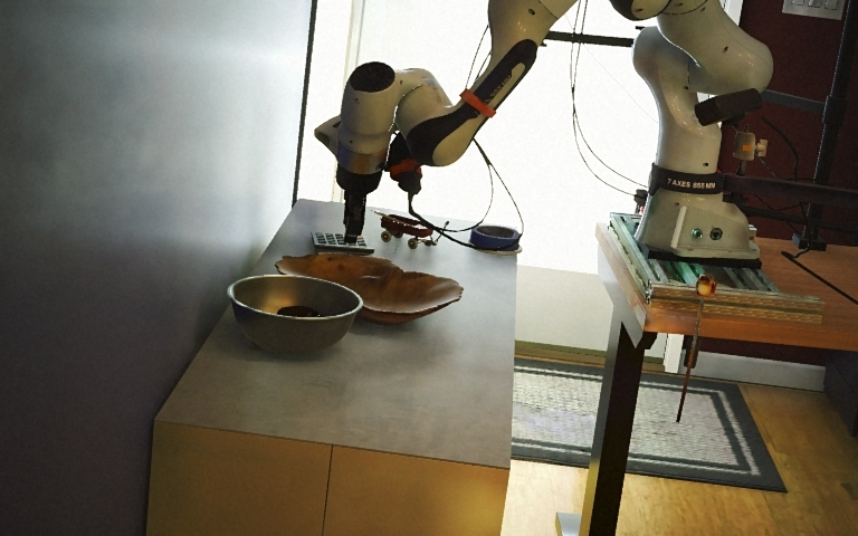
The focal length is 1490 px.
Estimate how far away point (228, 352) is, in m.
2.105
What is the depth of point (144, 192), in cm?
163.7
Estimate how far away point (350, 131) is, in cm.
237.2
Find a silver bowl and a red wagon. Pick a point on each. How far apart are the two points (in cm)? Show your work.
Silver bowl: pixel (335, 302), depth ≈ 220.9 cm
Red wagon: pixel (426, 235), depth ≈ 271.8 cm
Difference in the image plane ≈ 17.3 cm
Depth difference = 271.8 − 220.9 = 50.9 cm
Straight-line distance = √(difference in the image plane² + depth difference²) = √(17.3² + 50.9²) = 53.8 cm
